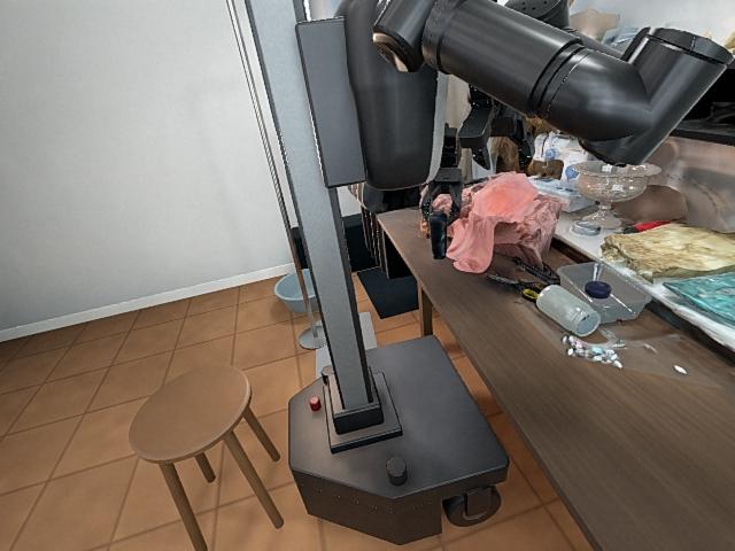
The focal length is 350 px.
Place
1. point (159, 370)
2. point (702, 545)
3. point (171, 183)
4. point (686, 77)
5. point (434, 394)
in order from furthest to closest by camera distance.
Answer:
point (171, 183)
point (159, 370)
point (434, 394)
point (702, 545)
point (686, 77)

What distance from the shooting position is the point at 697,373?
60.7cm

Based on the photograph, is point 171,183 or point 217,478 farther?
point 171,183

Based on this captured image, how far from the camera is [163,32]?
1.906m

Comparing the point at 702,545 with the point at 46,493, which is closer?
the point at 702,545

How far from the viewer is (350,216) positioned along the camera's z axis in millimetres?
2588

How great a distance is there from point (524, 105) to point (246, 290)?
2426mm

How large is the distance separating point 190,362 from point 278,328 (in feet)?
1.634

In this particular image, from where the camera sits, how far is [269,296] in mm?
2448

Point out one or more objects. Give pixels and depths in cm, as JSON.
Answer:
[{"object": "folded patterned fabric", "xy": [650, 251], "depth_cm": 78.9}, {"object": "clear plastic box", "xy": [626, 289], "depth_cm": 76.9}, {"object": "dark cylinder", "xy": [439, 218], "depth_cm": 90.8}, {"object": "clear glass footed bowl", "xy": [613, 181], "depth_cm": 91.6}]

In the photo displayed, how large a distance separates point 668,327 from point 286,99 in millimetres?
862

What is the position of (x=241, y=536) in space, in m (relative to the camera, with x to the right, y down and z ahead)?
(-0.405, 0.842, 1.143)

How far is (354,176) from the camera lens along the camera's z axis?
0.709 meters

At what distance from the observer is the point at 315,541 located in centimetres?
110.5

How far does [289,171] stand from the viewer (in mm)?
697

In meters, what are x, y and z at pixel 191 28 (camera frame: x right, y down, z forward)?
(-0.958, -1.344, 1.927)

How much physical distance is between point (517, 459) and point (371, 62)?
1.304m

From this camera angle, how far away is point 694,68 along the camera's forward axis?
1.044ft
